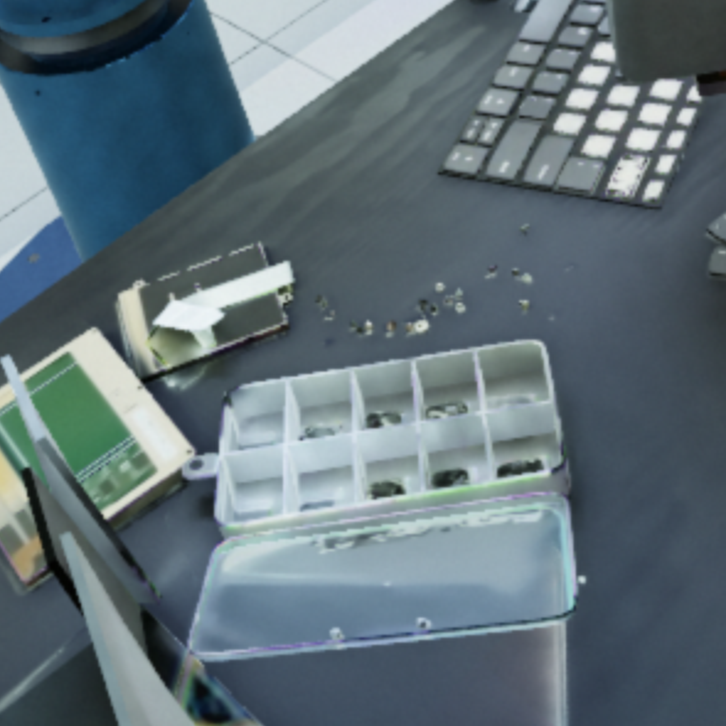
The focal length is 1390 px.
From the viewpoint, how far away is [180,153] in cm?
102.3

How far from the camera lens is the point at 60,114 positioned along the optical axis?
0.98 m

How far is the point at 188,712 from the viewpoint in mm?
479

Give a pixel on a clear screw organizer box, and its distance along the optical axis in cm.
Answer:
(390, 582), 48.7 cm

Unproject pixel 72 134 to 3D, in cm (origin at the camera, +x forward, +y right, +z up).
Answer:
(99.4, -20.7, 16.4)

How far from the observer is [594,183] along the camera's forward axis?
621 mm

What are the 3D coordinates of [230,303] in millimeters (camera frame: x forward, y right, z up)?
(618, -58, 27)

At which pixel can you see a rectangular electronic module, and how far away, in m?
[235, 284], 0.625 m

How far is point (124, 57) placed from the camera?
0.97m

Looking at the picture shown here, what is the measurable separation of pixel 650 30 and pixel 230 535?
0.24 meters

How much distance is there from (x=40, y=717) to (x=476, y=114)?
341mm

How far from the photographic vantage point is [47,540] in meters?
0.41

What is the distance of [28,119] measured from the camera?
100.6cm

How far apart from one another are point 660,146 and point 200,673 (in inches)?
12.33

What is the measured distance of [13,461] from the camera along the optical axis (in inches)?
23.06
